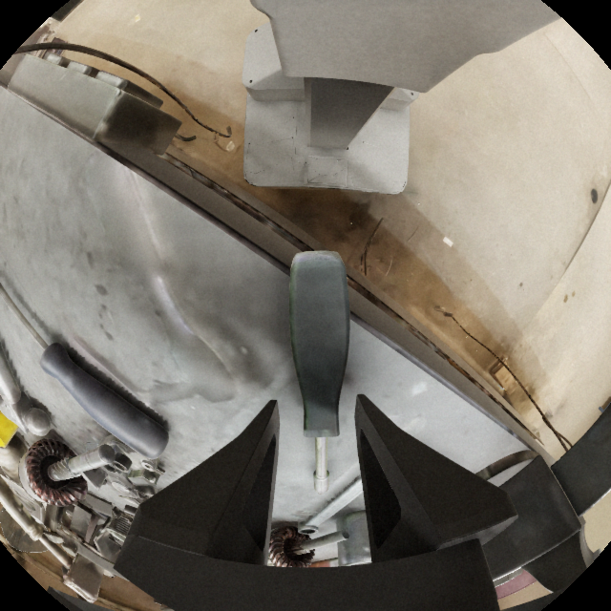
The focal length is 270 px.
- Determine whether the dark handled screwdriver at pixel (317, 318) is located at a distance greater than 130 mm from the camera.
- no
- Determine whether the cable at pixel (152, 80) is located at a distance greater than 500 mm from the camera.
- no
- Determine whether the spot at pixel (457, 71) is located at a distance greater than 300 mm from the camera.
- yes
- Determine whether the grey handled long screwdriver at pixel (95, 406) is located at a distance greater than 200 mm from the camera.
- no
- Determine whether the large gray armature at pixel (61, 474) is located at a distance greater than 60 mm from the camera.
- yes
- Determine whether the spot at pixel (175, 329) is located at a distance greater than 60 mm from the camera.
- yes
